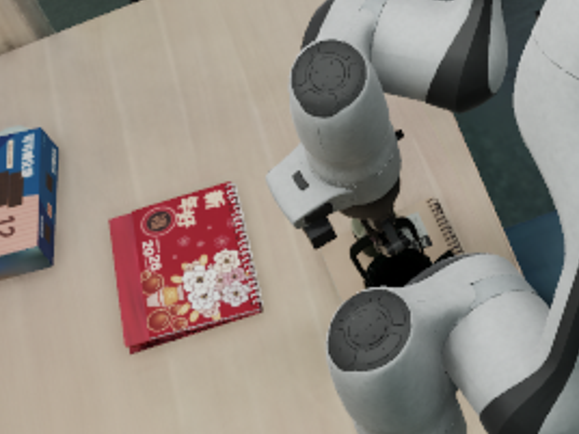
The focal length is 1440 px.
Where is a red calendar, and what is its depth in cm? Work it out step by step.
Position in the image: (158, 262)
Edge pixels: (117, 286), (250, 246)
Size in pixels = sqrt((250 - 117)**2 + (286 - 246)**2) = 139 px
True size ~ 17.5 cm
Depth = focal length * true size / size in pixels = 1440 * 17.5 / 139 = 181.3 cm
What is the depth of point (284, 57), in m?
2.002
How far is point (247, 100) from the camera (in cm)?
197.1
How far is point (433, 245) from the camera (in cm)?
170.6
